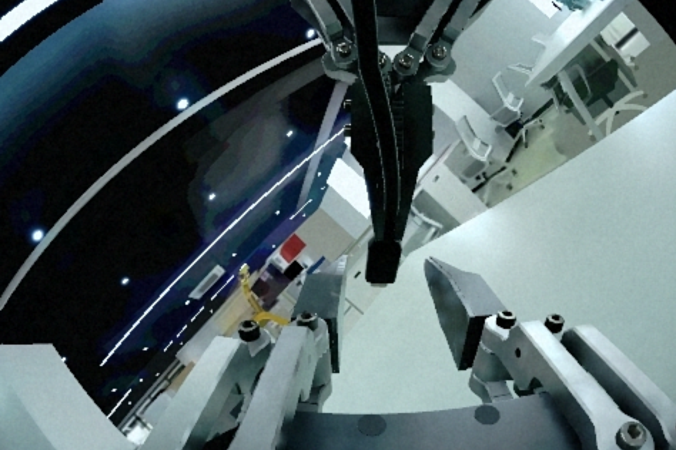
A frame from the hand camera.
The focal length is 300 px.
### how much to nudge the hand left or right for the spot at [576, 178]
27.6 cm right.

### vertical offset of the spot at [576, 178] from the tool axis in the gripper's own frame?
2.0 cm up.

### Q: how far are the fingertips from the spot at [611, 279]?
About 18.9 cm.

### remaining gripper advance to the spot at [652, 110]?
About 13.6 cm.

### Can you confirm the spot at [652, 110] lies to the right of the end effector? Write 1 for yes and 0 for no.
1

### How much more must the gripper move forward for its fingers to be level with the spot at [576, 178]?
About 20.8 cm.

